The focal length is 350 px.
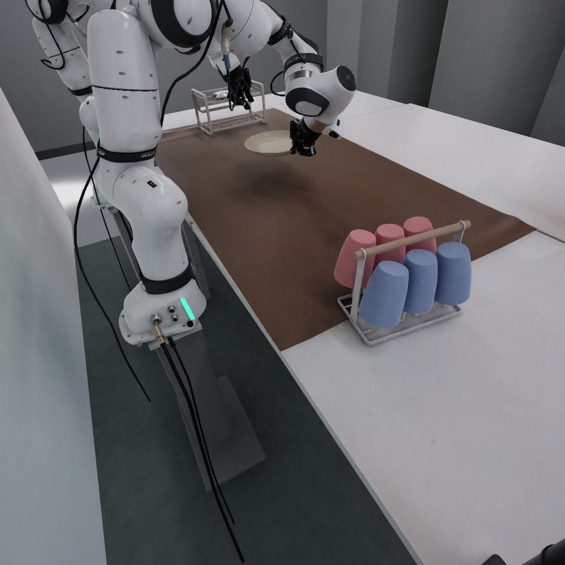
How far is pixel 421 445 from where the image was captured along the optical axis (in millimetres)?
531

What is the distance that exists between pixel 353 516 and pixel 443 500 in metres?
0.773

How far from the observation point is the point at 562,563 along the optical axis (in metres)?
0.268

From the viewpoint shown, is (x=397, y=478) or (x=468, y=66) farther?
(x=468, y=66)

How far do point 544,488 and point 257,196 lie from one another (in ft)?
3.345

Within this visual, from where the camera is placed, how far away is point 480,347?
660 mm

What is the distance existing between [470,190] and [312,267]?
650 mm

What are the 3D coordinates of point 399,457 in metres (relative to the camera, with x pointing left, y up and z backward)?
(-0.175, -0.261, -0.520)

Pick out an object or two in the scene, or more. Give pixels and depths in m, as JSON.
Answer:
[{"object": "blue cup", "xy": [377, 304], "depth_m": 0.609}, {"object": "white dish rack", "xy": [196, 100], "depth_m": 1.709}, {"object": "white cup rack", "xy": [382, 248], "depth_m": 0.614}, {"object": "beige plate", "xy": [275, 149], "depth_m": 1.240}]

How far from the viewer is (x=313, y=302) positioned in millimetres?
777

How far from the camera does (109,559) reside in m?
1.067

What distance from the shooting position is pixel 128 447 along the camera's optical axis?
52.08 inches

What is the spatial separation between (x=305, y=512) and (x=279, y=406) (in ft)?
1.255

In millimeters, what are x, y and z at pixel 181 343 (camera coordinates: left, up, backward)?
(268, -160, -925)

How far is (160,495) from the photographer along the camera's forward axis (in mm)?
1191

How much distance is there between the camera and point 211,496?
46.36 inches

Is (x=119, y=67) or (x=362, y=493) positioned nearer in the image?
(x=119, y=67)

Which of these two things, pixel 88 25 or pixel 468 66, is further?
pixel 468 66
